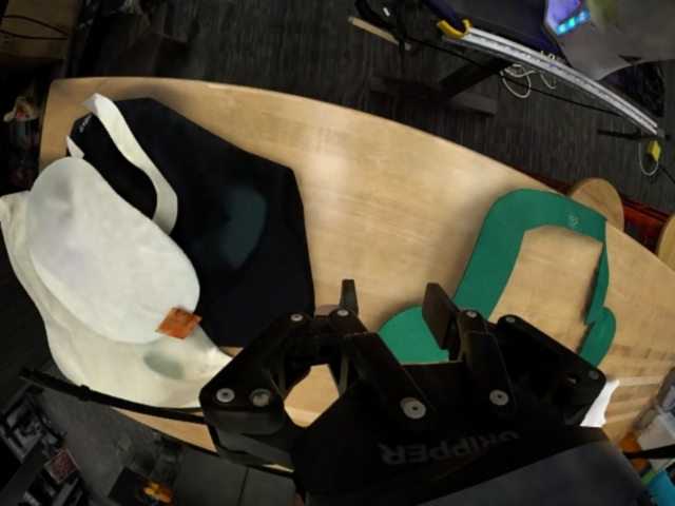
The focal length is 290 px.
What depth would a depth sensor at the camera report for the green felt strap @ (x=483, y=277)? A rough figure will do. ~27 centimeters
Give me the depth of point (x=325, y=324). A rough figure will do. ~12 centimeters
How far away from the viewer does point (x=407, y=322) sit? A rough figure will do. ~32 centimeters
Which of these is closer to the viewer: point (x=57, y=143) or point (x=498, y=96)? Point (x=57, y=143)
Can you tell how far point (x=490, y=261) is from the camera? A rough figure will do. ~26 centimeters
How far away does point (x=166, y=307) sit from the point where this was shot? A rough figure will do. ~30 centimeters
